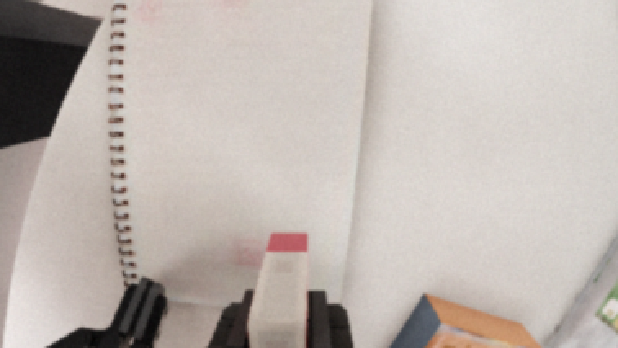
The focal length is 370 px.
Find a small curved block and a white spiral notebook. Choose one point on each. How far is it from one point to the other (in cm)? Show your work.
Small curved block: pixel (272, 309), depth ≈ 9.7 cm
White spiral notebook: pixel (226, 118), depth ≈ 19.3 cm
Difference in the image plane ≈ 8.3 cm
Depth difference = 19.3 - 9.7 = 9.6 cm
Total distance = √(difference in the image plane² + depth difference²) = √(8.3² + 9.6²) = 12.7 cm
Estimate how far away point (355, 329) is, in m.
0.242
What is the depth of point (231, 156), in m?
0.199
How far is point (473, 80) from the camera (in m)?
0.196
